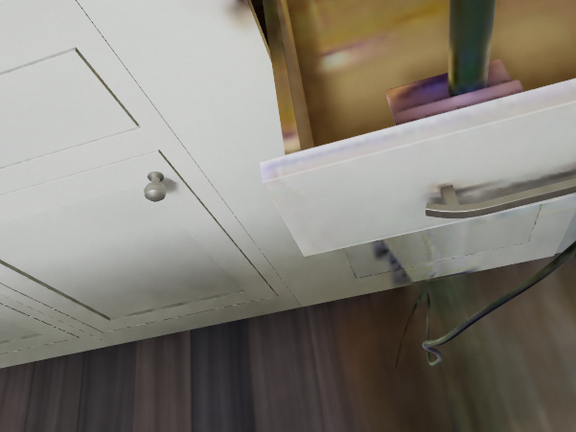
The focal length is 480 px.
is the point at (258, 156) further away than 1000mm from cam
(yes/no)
No.
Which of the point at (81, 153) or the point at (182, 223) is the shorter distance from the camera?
The point at (81, 153).
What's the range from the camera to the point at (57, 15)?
420mm.
